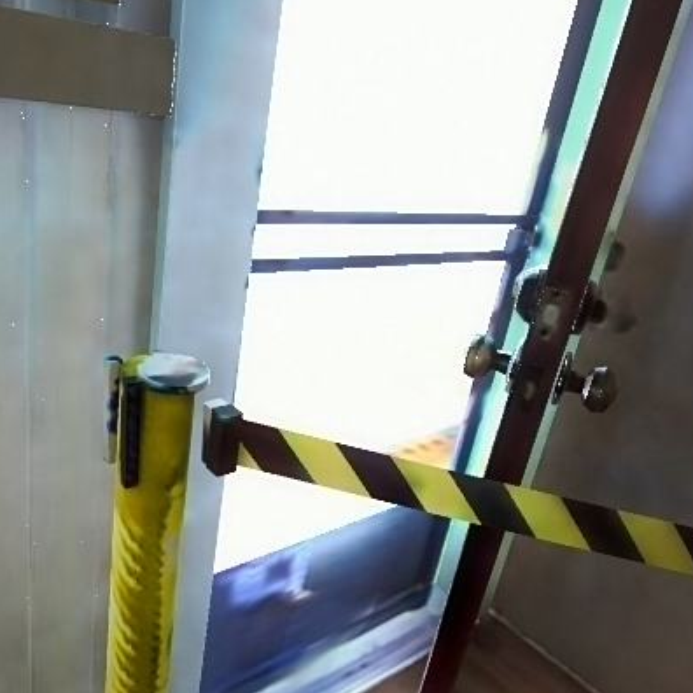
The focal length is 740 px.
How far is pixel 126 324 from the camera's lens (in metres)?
0.912

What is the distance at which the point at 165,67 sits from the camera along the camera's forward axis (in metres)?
0.809

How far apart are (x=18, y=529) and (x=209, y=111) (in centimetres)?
54.4

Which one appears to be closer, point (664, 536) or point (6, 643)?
point (664, 536)

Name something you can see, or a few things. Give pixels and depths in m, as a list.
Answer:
- door (650, 21): 0.649 m
- striped barrier (490, 506): 0.632 m

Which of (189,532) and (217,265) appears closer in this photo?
(217,265)

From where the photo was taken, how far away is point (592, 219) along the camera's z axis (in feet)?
2.331

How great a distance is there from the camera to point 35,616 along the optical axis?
98.9 cm

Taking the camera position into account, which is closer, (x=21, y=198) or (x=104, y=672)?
(x=21, y=198)

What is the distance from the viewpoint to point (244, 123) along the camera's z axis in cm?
88.5

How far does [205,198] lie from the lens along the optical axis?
88.9cm

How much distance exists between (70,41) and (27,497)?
0.511m

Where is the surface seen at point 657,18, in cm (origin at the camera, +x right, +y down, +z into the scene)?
(26.9, -28.1, 64.6)

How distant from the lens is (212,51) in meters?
0.828

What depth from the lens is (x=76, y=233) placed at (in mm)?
831

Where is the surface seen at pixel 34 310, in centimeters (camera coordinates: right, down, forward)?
(-33.2, -3.5, 83.3)

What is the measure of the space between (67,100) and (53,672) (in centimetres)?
76.4

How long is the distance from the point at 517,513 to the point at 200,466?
543 millimetres
